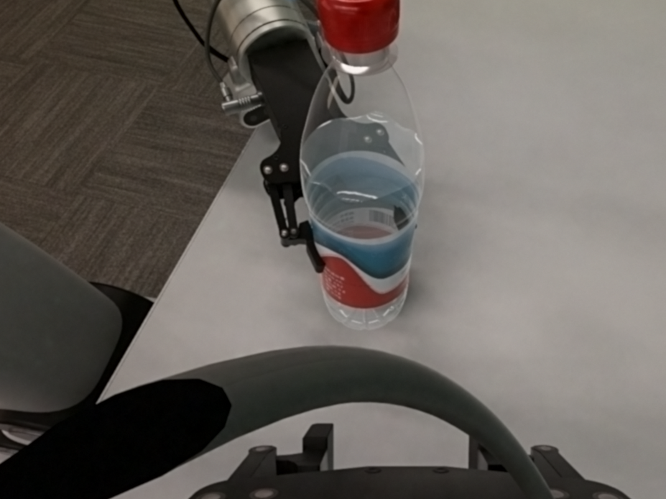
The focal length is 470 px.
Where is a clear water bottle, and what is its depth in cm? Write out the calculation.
Location: (363, 214)
Opposite edges: (302, 185), (423, 185)
Size in the image = 423 - 302 = 121 px
Physical size ≈ 6.4 cm
Depth = focal length · physical size / size in the image = 470 · 6.4 / 121 = 24.9 cm
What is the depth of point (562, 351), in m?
0.36
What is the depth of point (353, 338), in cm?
36.6
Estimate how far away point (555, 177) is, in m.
0.45
